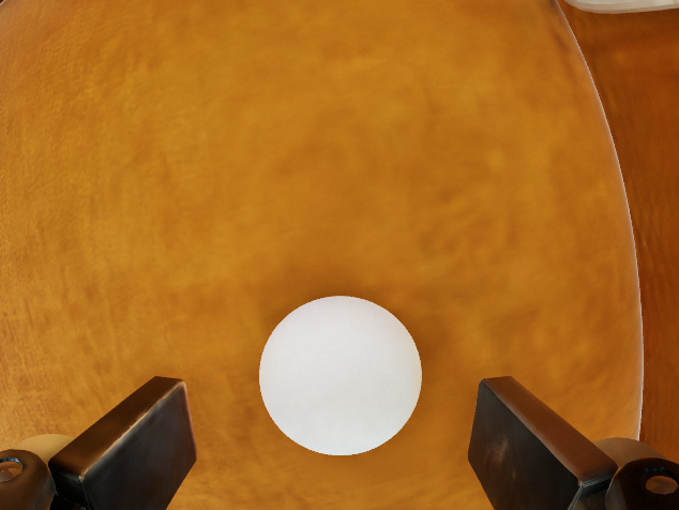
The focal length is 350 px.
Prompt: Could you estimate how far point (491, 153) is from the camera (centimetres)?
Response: 9.2 centimetres.

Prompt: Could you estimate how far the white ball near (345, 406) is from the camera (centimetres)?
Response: 5.8 centimetres.

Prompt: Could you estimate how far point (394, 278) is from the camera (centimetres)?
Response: 9.3 centimetres.

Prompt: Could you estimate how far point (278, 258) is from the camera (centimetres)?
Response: 9.2 centimetres.

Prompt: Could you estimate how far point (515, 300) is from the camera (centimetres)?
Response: 9.5 centimetres.

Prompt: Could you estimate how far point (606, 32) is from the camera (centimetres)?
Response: 9.0 centimetres.

